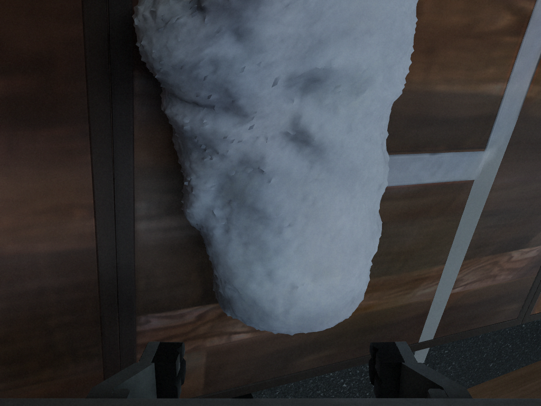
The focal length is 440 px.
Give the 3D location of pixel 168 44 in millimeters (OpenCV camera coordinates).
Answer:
(-37, -58, 160)

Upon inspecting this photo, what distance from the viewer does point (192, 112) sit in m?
0.18

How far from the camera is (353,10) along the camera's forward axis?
160mm

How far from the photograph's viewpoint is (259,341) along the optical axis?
35.6 centimetres

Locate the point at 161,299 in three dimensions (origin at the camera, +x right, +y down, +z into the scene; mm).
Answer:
(-73, 65, 299)

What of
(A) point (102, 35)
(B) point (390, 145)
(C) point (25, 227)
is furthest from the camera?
(B) point (390, 145)

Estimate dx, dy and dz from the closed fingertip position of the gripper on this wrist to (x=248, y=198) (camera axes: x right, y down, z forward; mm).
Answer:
(-12, -67, 4)

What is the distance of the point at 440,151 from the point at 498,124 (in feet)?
0.19

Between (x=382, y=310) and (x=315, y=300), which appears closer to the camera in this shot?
(x=315, y=300)

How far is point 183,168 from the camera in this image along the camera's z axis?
0.21 metres

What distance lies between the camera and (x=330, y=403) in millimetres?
133

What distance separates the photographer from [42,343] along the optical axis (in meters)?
0.28

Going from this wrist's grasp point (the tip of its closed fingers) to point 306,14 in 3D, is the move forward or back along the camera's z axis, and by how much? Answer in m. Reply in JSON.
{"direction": "back", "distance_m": 0.035}

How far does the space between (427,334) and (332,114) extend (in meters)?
0.35

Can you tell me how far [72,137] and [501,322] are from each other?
491mm

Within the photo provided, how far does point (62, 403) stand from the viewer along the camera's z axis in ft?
0.44

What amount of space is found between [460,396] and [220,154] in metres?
0.13

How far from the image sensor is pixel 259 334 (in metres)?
0.35

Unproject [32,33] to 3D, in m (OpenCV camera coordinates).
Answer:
(-0.110, -0.078, 0.204)

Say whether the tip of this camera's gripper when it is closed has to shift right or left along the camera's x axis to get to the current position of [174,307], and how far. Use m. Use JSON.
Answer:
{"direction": "left", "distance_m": 0.069}

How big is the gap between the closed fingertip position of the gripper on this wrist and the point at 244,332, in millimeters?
161

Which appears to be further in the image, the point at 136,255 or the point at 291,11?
the point at 136,255

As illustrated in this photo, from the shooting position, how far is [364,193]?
0.21 meters

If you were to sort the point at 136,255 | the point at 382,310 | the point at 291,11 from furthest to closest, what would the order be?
the point at 382,310 → the point at 136,255 → the point at 291,11

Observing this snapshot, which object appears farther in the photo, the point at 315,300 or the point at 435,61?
the point at 435,61

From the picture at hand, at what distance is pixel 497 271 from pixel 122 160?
1.290 feet

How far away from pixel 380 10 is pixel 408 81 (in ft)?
0.50
